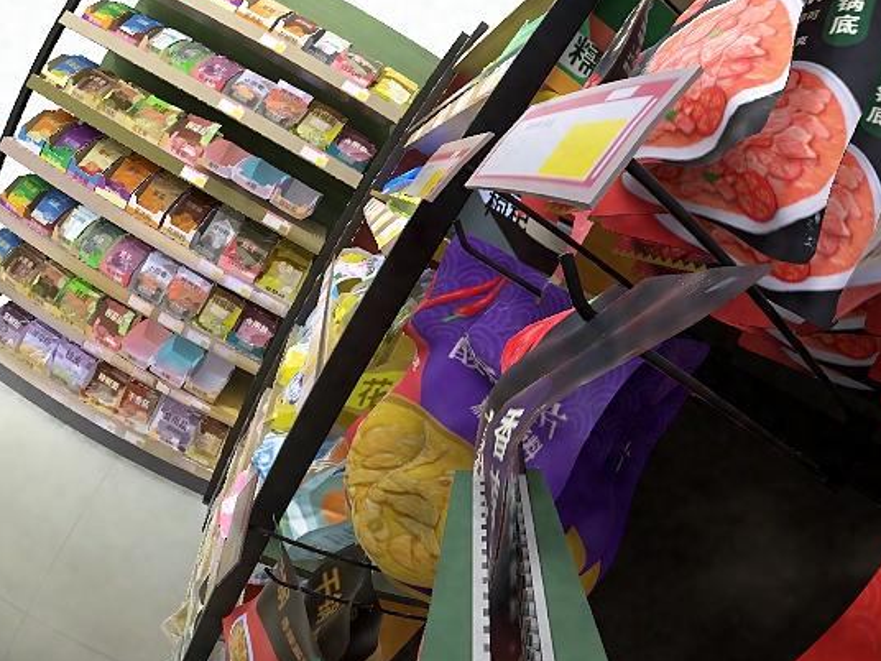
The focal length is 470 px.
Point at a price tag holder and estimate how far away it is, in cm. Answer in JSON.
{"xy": [451, 168], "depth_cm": 24.6}
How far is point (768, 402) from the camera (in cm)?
32.6
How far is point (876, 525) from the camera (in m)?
0.205
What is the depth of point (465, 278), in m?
0.364
